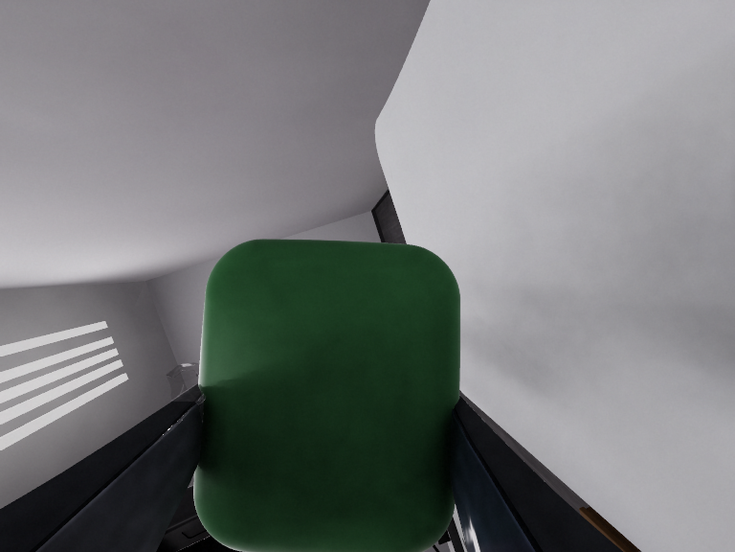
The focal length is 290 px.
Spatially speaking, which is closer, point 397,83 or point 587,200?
point 587,200

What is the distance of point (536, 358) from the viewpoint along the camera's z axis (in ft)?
0.83

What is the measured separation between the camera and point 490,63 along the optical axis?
193 mm

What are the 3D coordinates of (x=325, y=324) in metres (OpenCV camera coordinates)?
(-0.012, 0.014, 0.084)

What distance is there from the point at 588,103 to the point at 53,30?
0.79 metres

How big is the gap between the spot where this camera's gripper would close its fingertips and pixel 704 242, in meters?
0.16

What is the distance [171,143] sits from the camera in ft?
2.96

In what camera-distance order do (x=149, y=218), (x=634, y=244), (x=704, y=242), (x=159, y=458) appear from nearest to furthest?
(x=159, y=458) < (x=704, y=242) < (x=634, y=244) < (x=149, y=218)

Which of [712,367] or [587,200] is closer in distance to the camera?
[712,367]

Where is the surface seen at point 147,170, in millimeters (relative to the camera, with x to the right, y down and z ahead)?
(-766, -369, 1010)

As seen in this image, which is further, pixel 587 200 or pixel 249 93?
pixel 249 93

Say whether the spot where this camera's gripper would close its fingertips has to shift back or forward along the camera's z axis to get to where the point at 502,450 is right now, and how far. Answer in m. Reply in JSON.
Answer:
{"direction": "back", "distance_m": 0.031}

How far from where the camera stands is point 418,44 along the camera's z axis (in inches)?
10.60

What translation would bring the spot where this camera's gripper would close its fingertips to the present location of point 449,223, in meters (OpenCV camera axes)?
(0.105, -0.101, 0.224)

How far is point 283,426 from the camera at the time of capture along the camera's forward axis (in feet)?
0.27

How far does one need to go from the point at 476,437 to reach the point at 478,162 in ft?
0.73

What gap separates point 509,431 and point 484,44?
39.2 cm

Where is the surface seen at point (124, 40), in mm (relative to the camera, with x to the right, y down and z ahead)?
(-451, -437, 539)

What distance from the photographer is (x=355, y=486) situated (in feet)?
0.27

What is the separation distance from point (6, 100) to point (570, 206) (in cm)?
98.6

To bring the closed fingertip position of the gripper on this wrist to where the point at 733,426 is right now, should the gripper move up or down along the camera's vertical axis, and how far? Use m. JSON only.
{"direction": "down", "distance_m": 0.025}

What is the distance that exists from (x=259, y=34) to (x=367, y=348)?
0.79 m

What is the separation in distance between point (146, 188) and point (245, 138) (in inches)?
18.86

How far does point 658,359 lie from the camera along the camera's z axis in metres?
0.15

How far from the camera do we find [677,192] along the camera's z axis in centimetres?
11.9

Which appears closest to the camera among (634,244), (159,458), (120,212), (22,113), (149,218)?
(159,458)

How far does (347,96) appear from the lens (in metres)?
0.96
